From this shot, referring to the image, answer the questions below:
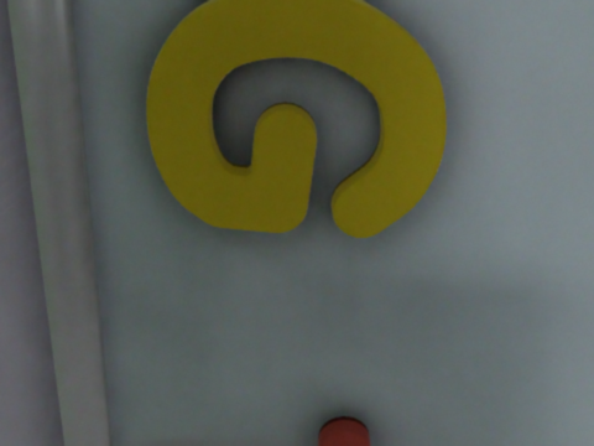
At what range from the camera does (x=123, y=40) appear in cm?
10.5

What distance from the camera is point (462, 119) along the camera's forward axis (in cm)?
11.0

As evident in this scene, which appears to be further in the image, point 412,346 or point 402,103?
point 412,346

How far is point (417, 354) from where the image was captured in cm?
12.9

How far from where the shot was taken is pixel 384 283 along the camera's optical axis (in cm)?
12.3

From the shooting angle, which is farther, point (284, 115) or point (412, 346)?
point (412, 346)

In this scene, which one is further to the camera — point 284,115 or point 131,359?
point 131,359

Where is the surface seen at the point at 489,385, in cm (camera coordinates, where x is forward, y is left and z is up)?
(13.2, -3.4, -2.9)

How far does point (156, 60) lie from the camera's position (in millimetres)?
102

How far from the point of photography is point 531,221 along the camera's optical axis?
0.118 metres

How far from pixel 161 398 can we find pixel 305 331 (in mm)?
30

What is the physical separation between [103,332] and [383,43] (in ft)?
0.223

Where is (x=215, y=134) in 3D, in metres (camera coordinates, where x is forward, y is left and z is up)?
(0.111, 0.012, 0.013)

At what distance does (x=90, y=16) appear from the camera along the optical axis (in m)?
0.103

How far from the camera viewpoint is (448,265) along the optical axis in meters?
0.121

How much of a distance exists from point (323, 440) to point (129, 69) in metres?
0.073

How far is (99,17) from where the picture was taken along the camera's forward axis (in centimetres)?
10.3

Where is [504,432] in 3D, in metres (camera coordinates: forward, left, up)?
(0.137, -0.038, -0.039)

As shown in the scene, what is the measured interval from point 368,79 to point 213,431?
7.2 centimetres

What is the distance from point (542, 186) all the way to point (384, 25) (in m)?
0.037
